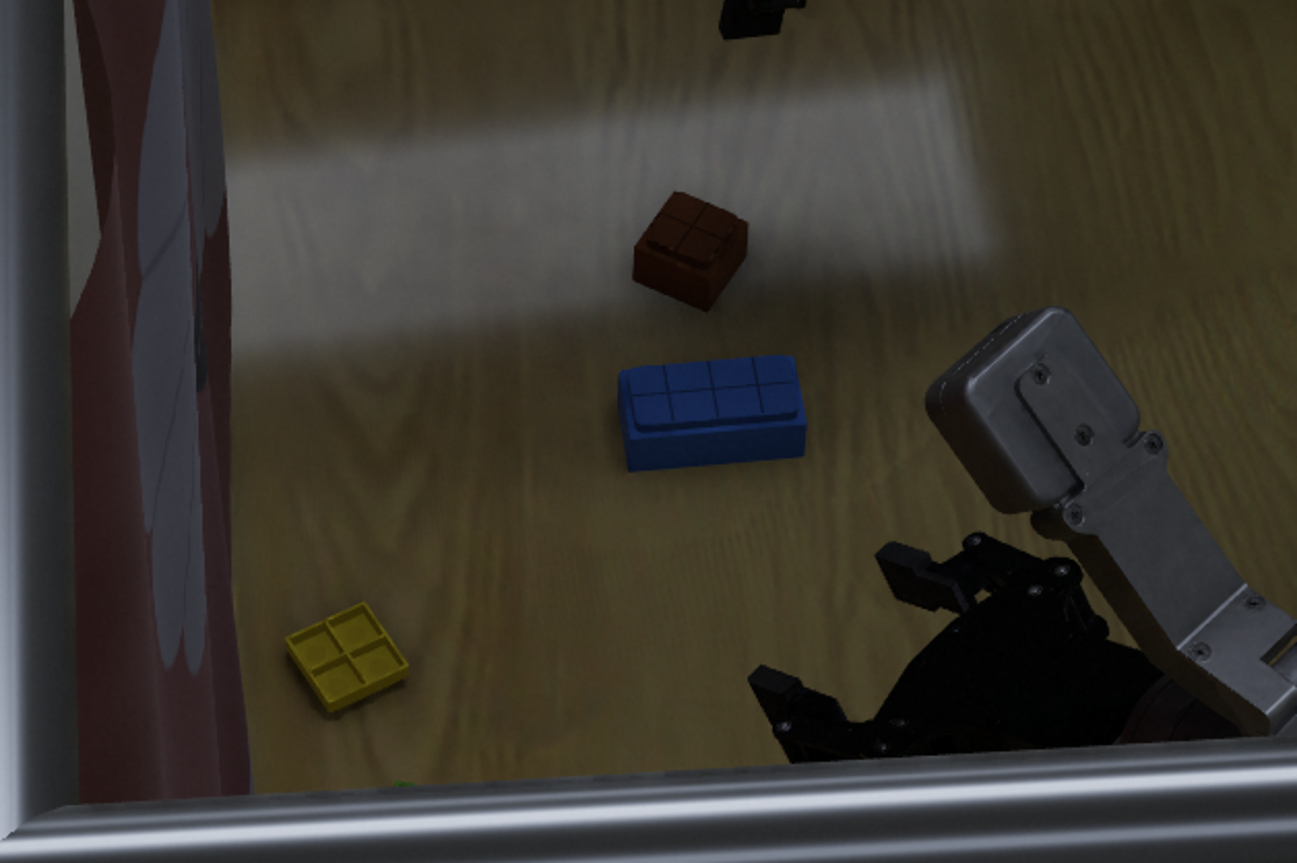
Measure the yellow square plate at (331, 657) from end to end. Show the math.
True size ≈ 3.3 cm
Endpoints: (305, 677), (388, 636)
Apparent size = √((388 - 305)² + (677 - 636)²) = 93 px
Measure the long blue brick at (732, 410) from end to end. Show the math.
True size ≈ 6.5 cm
Endpoints: (619, 420), (802, 404)
Apparent size = √((802 - 619)² + (420 - 404)²) = 184 px
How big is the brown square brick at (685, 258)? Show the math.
True size ≈ 3.7 cm
Endpoints: (668, 294), (713, 204)
Apparent size = √((713 - 668)² + (294 - 204)²) = 101 px
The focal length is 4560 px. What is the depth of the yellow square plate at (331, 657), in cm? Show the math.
Distance = focal length · true size / apparent size = 4560 · 3.3 / 93 = 161.8 cm
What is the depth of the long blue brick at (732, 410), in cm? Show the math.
Distance = focal length · true size / apparent size = 4560 · 6.5 / 184 = 161.1 cm
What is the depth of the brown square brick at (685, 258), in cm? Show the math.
Distance = focal length · true size / apparent size = 4560 · 3.7 / 101 = 167.0 cm
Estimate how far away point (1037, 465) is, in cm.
119.4
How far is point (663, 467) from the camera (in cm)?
162.5
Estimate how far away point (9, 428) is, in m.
0.52
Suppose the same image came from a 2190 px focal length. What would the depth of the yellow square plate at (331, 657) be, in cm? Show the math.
Distance = focal length · true size / apparent size = 2190 · 3.3 / 93 = 77.7 cm
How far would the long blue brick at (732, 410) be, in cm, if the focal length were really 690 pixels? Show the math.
Distance = focal length · true size / apparent size = 690 · 6.5 / 184 = 24.4 cm
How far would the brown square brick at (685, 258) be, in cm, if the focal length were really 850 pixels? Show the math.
Distance = focal length · true size / apparent size = 850 · 3.7 / 101 = 31.1 cm
